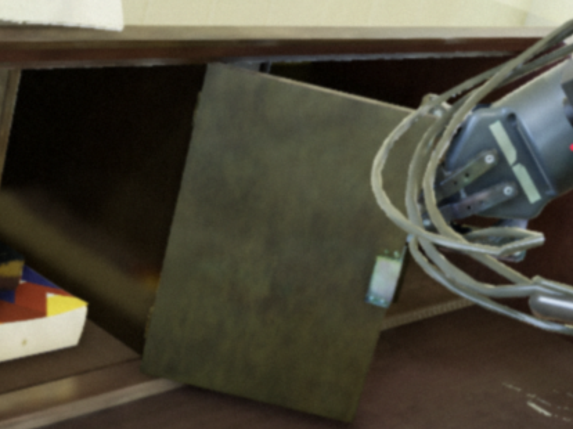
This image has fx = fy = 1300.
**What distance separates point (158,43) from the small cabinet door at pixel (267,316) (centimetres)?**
About 21.1 cm.

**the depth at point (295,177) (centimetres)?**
About 84.5 cm.

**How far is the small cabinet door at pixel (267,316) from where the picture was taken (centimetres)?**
About 87.8 cm.

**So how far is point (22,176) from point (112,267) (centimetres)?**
About 11.5 cm.

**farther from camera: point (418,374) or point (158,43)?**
Point (418,374).

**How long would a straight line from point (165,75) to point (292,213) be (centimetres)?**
About 12.7 cm.

